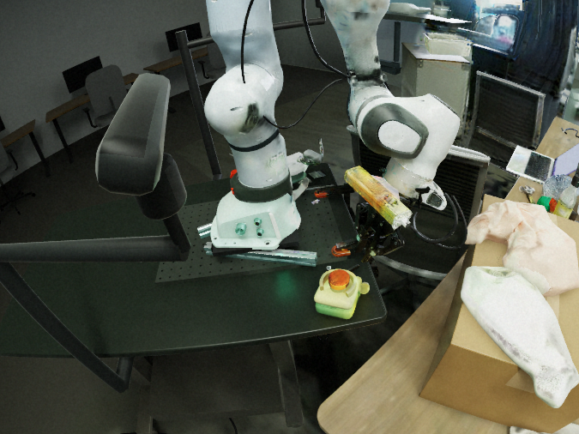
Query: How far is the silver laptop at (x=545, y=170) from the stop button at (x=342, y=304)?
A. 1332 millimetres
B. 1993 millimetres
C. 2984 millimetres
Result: A
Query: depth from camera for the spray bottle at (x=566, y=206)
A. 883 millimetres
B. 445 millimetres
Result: A
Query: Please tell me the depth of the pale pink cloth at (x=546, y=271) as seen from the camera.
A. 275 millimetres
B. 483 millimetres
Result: B
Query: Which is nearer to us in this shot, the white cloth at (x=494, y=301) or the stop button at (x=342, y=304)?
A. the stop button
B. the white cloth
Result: B
